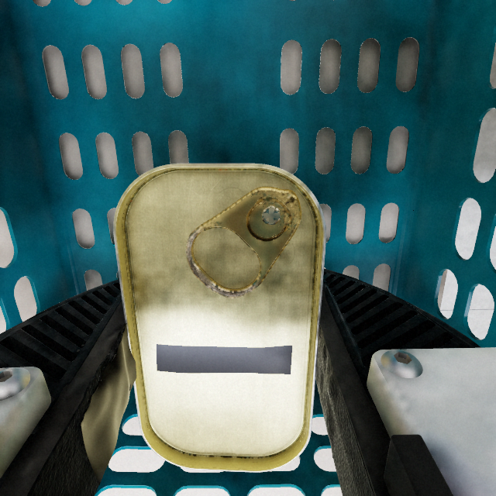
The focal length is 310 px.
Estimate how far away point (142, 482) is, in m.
0.15
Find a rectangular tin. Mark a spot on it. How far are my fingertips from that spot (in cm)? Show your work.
Where the fingertips would meet: pixel (230, 294), depth: about 12.5 cm
Rectangular tin: pixel (213, 315), depth: about 9.2 cm
Ahead = object depth - fingertip depth = 9.2 - 12.5 = -3.3 cm
Right of the fingertips: about -0.3 cm
Down from the fingertips: about 0.1 cm
Straight-line distance = sqrt(ahead^2 + right^2 + down^2) = sqrt((-3.3)^2 + (-0.3)^2 + 0.1^2) = 3.3 cm
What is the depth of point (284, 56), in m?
0.15
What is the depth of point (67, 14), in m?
0.14
